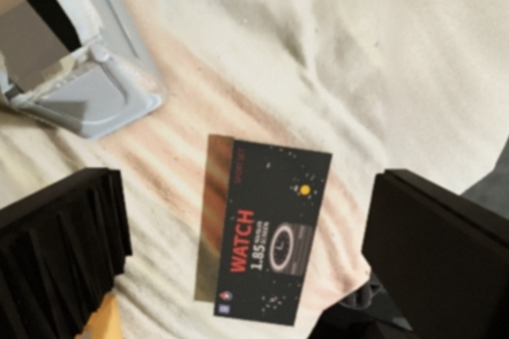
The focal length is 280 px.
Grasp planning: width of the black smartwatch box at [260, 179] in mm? 94 mm
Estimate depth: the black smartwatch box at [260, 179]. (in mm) 273 mm
